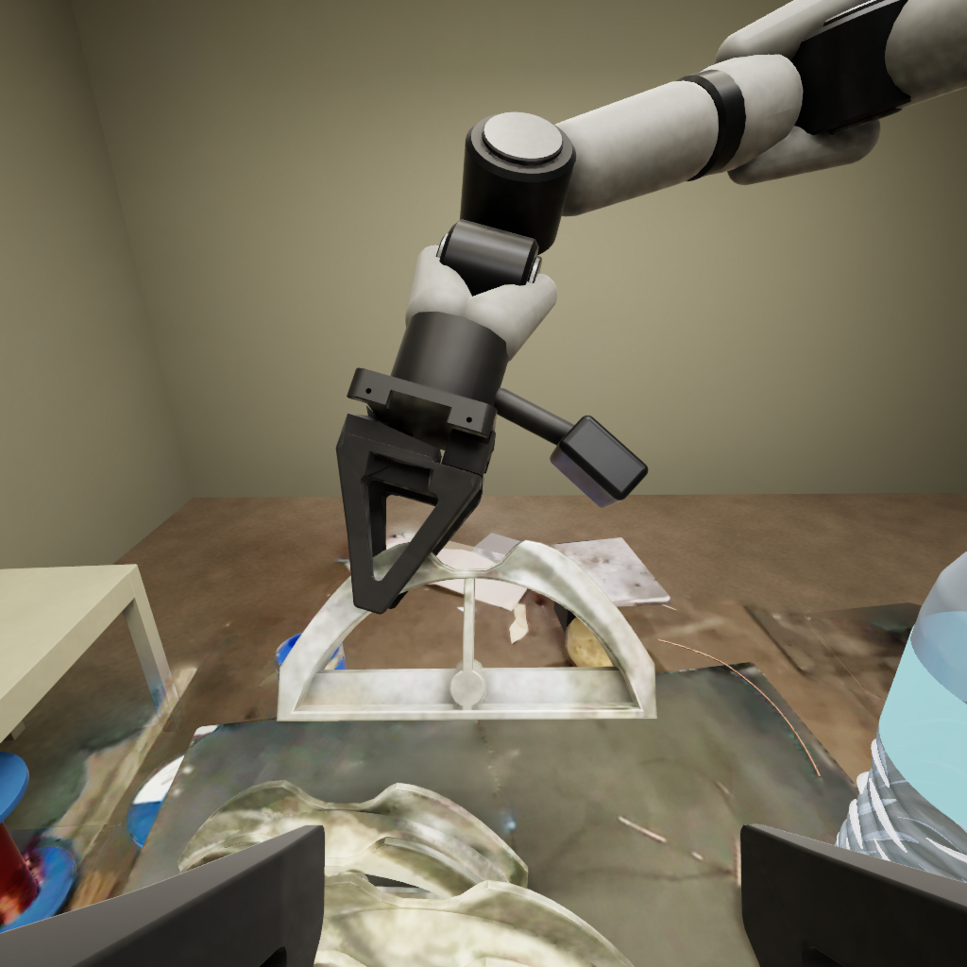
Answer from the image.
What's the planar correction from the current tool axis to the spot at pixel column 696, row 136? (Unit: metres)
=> Shift 0.131 metres right and 0.291 metres up.
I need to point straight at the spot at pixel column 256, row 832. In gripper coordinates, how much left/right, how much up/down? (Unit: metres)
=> Go 0.117 metres left and 0.106 metres down.
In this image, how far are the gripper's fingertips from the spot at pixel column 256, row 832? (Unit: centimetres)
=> roughly 24.5 centimetres
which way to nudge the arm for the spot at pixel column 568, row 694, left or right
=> From what I can see, right.
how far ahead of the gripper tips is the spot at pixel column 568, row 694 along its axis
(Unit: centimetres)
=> Close to 18.1 centimetres.
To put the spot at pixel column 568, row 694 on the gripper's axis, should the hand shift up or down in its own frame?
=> Go down.
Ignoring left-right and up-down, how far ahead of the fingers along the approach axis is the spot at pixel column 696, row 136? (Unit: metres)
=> Approximately 0.259 metres.
